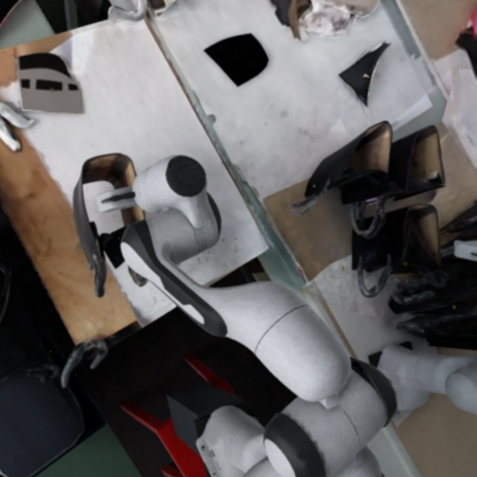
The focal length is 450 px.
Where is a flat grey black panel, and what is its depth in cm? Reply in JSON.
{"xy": [43, 76], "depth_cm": 118.1}
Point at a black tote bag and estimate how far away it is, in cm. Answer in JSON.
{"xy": [350, 174], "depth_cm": 123.5}
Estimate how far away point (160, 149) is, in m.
1.28
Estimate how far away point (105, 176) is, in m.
1.11
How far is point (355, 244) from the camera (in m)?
1.45
